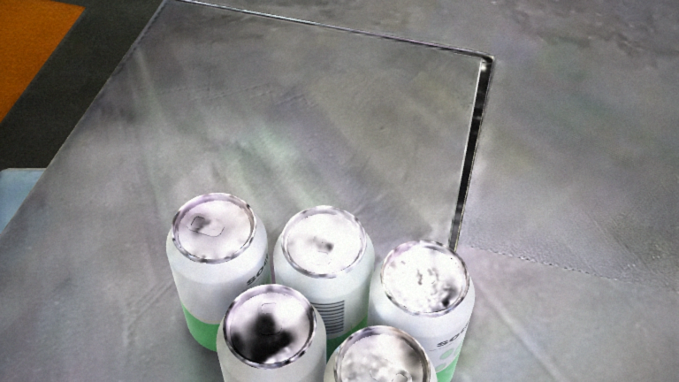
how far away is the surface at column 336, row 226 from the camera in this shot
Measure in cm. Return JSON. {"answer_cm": 49.1}
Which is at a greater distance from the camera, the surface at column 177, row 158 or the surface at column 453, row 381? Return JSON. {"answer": "surface at column 177, row 158"}
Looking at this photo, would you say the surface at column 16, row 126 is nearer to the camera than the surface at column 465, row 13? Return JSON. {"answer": false}
